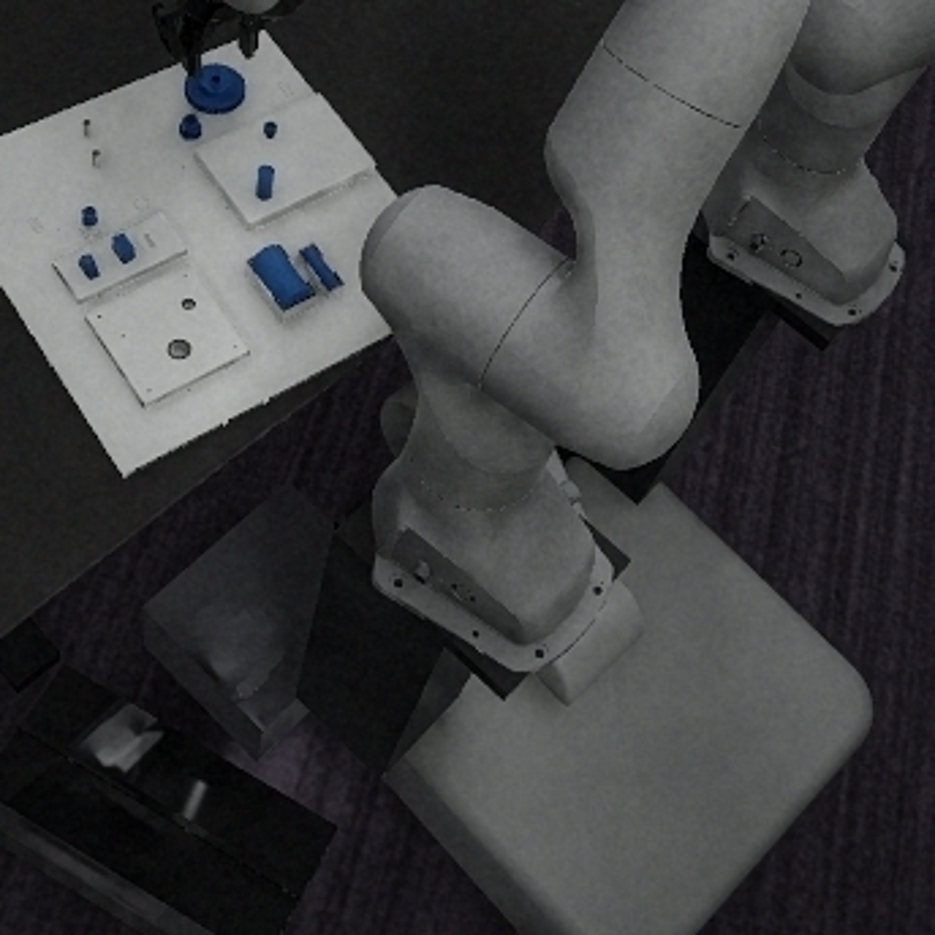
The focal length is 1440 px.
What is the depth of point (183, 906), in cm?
166.6
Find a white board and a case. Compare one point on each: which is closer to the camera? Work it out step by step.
White board: pixel (148, 387), depth ~ 129.4 cm
Case: pixel (137, 778), depth ~ 173.3 cm
Compare the depths: 129.4 < 173.3
Answer: white board
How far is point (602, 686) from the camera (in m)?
1.770
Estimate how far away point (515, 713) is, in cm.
173.6
